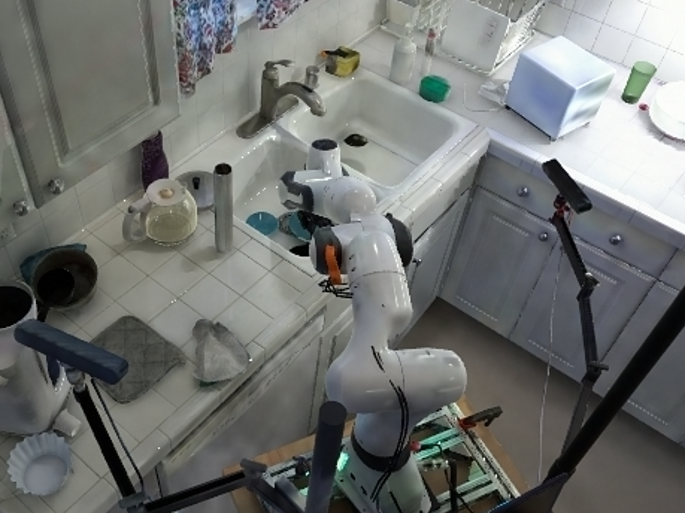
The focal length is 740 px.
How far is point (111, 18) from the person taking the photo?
1242 mm

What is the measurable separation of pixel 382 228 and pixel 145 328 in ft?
2.09

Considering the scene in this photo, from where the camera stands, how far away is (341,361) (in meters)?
1.32

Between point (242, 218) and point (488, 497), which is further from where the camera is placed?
point (242, 218)

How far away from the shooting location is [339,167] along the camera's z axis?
190.6cm

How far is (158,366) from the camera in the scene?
1672mm

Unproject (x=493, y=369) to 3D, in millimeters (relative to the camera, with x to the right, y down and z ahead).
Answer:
(569, 433, 2893)

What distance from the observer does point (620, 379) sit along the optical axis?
1.23 m

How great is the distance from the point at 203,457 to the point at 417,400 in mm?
705

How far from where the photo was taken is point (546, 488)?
3.696 ft

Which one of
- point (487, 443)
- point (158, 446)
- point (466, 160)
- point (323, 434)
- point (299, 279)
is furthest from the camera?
point (466, 160)

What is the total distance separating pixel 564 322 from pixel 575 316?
2.20 inches

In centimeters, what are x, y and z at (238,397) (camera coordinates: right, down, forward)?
(-25.2, 33.9, 174.7)

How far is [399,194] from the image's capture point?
2.15m

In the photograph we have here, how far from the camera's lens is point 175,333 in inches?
68.91

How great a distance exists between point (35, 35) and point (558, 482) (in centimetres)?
106.2
